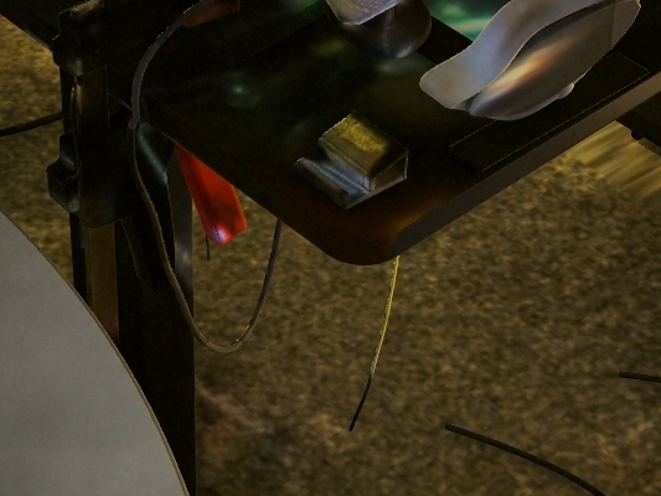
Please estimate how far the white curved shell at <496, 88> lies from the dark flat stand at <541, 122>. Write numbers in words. three inches
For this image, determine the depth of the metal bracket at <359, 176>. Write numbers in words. forty-one inches
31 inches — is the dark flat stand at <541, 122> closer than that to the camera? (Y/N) N
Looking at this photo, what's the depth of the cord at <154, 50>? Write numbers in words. forty-three inches
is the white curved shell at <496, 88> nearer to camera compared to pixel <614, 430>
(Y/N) Y
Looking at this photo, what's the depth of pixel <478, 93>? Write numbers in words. thirty-nine inches
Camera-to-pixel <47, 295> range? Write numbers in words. forty-three inches
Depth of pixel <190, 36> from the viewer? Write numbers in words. forty-five inches
